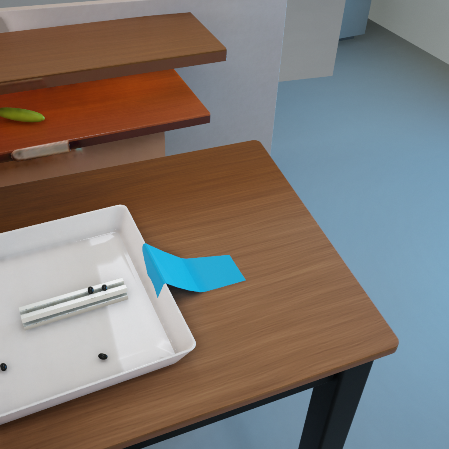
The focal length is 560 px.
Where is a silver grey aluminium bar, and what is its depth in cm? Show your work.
Position in the image: (52, 314)
Endpoints: (21, 319), (126, 287)
Size in the image = sqrt((126 - 21)**2 + (319 - 287)**2) = 110 px
Real size ~ 12.1 cm
Distance from the camera = focal length * real size / size in the image = 560 * 12.1 / 110 = 61.6 cm
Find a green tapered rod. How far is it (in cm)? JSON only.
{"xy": [5, 114], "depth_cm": 126.8}
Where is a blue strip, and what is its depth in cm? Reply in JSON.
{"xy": [187, 273], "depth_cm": 71.0}
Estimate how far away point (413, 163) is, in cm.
224.4
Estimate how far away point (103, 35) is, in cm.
132.6
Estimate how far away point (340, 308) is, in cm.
68.3
